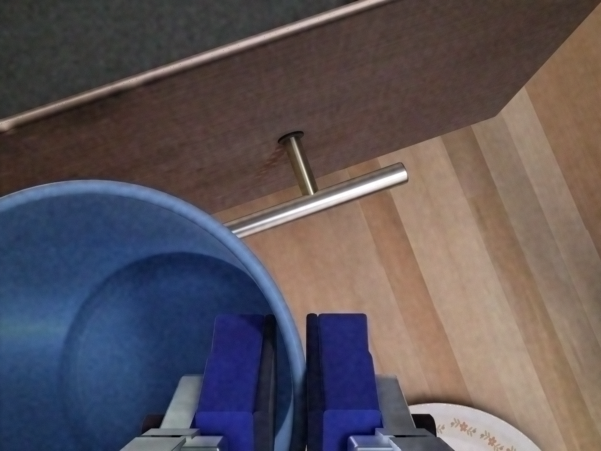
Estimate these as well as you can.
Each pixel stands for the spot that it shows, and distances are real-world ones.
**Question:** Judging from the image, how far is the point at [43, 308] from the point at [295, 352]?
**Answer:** 95 millimetres

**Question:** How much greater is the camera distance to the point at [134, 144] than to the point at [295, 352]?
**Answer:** 117 millimetres

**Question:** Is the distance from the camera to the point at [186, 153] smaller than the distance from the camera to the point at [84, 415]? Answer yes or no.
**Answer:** no

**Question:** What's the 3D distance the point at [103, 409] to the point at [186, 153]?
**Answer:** 104 millimetres

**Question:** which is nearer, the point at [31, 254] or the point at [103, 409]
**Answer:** the point at [31, 254]

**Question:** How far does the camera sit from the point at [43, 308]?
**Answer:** 174 millimetres

